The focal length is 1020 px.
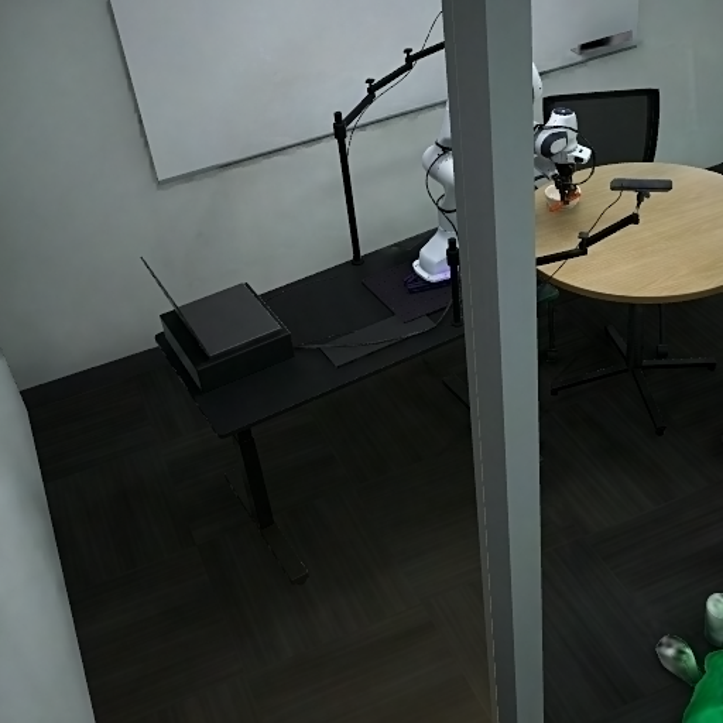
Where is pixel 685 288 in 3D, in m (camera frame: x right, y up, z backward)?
(1.048, 0.235, -3.289)

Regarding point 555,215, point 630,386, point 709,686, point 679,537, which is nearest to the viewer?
point 709,686

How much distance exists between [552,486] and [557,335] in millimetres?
911

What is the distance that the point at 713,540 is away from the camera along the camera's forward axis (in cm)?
339.1

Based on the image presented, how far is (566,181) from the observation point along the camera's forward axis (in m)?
3.392

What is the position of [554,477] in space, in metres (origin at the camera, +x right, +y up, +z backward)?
(0.702, -0.424, -3.705)

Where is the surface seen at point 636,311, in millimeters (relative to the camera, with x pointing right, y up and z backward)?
(1035, 189, -3834)

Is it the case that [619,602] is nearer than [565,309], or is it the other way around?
[619,602]

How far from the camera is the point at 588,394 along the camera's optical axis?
404.5cm

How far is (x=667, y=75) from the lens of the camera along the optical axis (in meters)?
4.733

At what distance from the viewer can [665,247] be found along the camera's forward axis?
349.0 cm

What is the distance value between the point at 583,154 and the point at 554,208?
9.24 inches

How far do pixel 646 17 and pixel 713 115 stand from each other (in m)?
0.719

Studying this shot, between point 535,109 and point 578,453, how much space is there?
1.663 meters

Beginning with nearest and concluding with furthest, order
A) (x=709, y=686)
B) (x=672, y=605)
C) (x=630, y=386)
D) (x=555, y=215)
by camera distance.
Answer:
(x=709, y=686)
(x=672, y=605)
(x=555, y=215)
(x=630, y=386)

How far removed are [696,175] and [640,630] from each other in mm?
1738

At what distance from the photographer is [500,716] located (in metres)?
2.164

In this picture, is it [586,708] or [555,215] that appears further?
[555,215]

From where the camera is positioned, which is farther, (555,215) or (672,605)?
(555,215)

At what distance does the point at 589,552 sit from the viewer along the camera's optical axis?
11.192 feet

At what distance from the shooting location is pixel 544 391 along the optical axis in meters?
4.090

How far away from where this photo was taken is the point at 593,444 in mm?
3819

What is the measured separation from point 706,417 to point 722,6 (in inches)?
79.49
